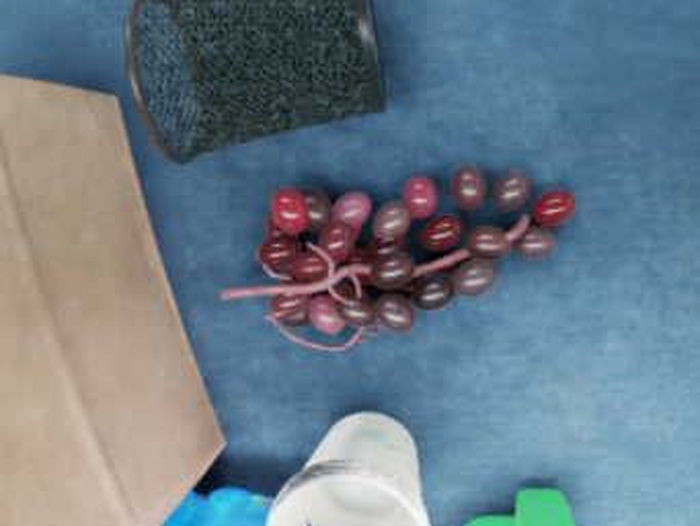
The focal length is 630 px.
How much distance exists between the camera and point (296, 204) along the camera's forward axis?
0.286m

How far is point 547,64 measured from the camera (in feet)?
0.970

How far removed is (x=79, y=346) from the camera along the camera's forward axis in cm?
25.4

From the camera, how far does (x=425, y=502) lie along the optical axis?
1.104 feet

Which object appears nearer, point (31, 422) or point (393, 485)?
point (31, 422)

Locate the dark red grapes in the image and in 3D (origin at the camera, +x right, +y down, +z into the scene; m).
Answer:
(532, 241), at (0.087, -0.011, 0.291)

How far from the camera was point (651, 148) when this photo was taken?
29.2cm

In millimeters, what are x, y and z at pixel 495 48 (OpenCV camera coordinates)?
(70, -110, 299)

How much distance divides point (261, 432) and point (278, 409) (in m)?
0.018

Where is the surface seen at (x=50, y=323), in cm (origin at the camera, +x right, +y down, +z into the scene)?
(-12.6, 2.2, 24.2)

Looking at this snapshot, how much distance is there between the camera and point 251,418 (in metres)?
0.345

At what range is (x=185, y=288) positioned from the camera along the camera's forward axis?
0.340 metres

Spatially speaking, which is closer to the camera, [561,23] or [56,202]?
[56,202]

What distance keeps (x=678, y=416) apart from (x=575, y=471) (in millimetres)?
67

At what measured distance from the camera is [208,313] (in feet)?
1.115

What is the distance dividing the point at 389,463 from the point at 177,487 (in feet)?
0.352

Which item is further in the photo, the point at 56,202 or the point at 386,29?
the point at 386,29

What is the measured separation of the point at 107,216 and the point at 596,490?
303 millimetres
